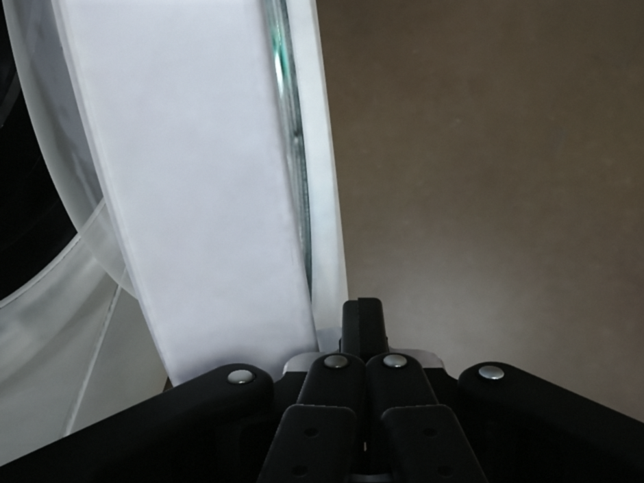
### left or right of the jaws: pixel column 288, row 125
Left.

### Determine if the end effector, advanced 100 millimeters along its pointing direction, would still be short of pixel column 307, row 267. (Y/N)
Y.

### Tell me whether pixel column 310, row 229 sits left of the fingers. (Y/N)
Y.

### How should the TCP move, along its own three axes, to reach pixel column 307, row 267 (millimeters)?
39 millimeters left / 81 millimeters down / 297 millimeters forward.

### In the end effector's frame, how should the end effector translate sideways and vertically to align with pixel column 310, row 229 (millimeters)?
38 millimeters left / 59 millimeters down.

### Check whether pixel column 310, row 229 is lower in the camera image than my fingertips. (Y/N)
N.

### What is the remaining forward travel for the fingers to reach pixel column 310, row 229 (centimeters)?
33.8 centimeters.

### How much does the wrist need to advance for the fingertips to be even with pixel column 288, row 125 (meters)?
0.392 meters.

